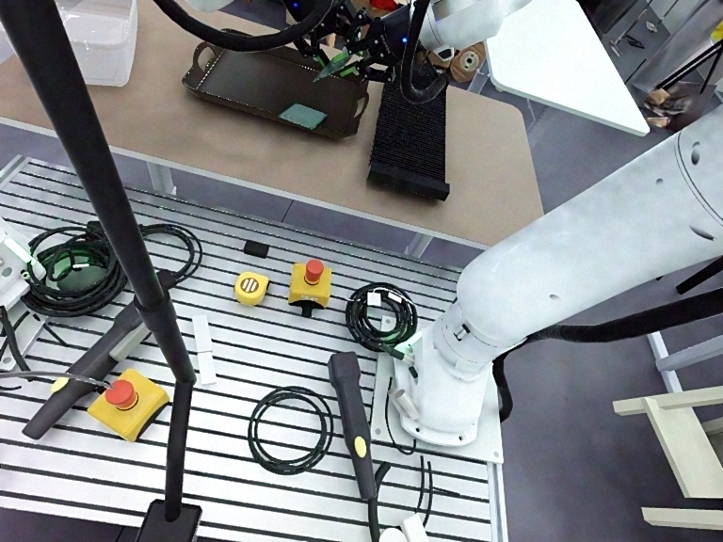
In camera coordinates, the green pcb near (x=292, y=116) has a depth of 84 cm.
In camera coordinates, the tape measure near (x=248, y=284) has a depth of 73 cm.
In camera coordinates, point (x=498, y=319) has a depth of 40 cm.
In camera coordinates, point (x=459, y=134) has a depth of 102 cm.
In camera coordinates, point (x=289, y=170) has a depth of 79 cm.
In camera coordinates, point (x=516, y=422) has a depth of 158 cm.
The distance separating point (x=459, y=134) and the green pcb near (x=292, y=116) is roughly 46 cm.
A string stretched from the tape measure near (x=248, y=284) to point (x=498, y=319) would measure 49 cm.
